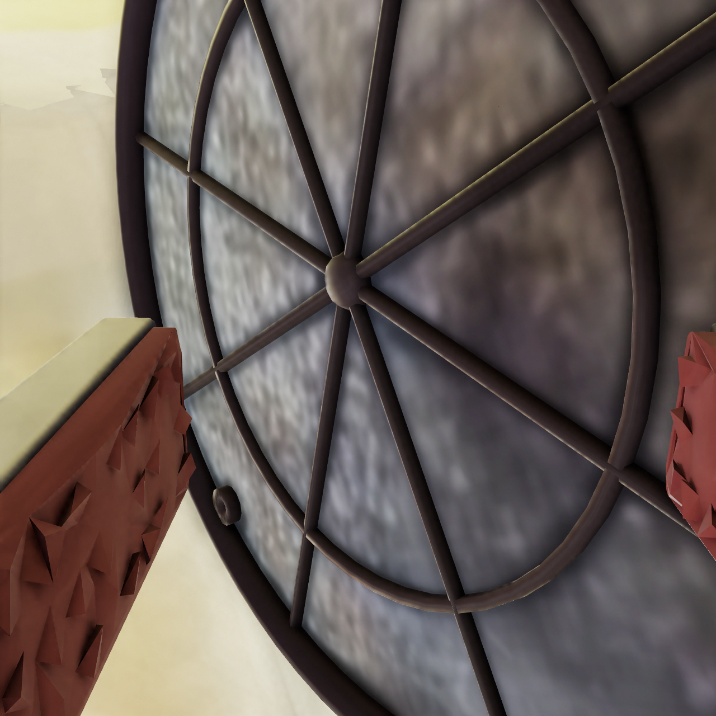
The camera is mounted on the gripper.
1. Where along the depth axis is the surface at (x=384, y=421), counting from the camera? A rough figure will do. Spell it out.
Five inches.
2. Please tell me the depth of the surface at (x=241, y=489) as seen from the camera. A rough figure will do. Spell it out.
Seven inches.
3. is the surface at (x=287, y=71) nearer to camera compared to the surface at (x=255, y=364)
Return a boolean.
True
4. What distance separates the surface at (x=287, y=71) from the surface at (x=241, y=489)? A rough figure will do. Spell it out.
Four inches.
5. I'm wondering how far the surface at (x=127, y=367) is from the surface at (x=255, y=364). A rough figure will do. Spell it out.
Four inches.
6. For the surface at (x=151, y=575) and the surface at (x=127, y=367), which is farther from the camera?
The surface at (x=151, y=575).
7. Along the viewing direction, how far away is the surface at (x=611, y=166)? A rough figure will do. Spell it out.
Three inches.
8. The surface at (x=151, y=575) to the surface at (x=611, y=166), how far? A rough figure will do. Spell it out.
Six inches.
